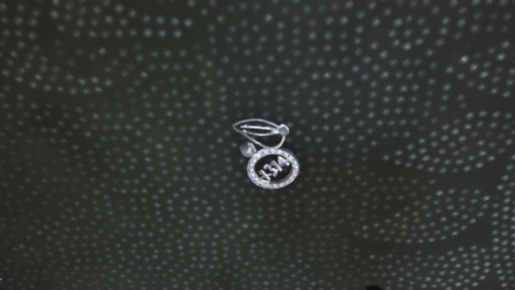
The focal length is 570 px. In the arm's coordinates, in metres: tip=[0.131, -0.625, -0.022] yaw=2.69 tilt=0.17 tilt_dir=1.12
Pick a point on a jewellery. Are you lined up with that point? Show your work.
Jewellery: at (245, 146)
Where the gripper would land: (272, 176)
Error right in the image ≈ -0.007 m
Error up in the image ≈ 0.011 m
Image right, in the arm's axes = (cos(yaw), sin(yaw)) = (cos(2.69), sin(2.69)) = (-0.900, 0.436)
Image up, in the arm's axes = (-sin(yaw), cos(yaw)) = (-0.436, -0.900)
Move = error right × image right + error up × image up = -0.007 × (-0.900, 0.436) + 0.011 × (-0.436, -0.900) = (0.002, -0.013) m
New position = tip + move = (0.131, -0.625) + (0.002, -0.013) = (0.133, -0.638) m
Distance to move = √(0.002² + (-0.013)²) = 0.013 m
Lined up (within 0.02 m)? 0.013 < 0.02, so yes
